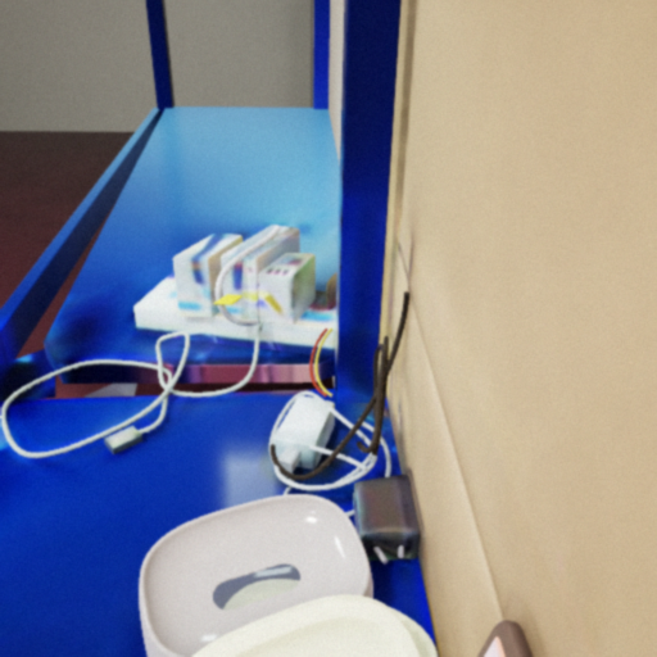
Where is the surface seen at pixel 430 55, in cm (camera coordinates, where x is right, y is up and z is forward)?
(6.2, 16.6, 41.3)

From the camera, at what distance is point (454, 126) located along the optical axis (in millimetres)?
352

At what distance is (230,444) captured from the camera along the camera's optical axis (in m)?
0.569

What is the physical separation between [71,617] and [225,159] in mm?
970

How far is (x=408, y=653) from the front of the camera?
354 mm

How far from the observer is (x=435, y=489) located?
0.409 meters

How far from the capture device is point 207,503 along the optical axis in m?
0.510

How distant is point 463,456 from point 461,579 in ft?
0.214

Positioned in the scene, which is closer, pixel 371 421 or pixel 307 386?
pixel 371 421

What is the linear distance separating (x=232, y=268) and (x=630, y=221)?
50.8cm

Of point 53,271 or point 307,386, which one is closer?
point 53,271

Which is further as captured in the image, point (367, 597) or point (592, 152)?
point (367, 597)

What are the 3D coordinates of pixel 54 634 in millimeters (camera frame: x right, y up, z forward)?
(-168, -187, 414)

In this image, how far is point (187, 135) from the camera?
139.8 cm

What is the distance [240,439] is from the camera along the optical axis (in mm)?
575

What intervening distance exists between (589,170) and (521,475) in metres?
0.117

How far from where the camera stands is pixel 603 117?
0.183m
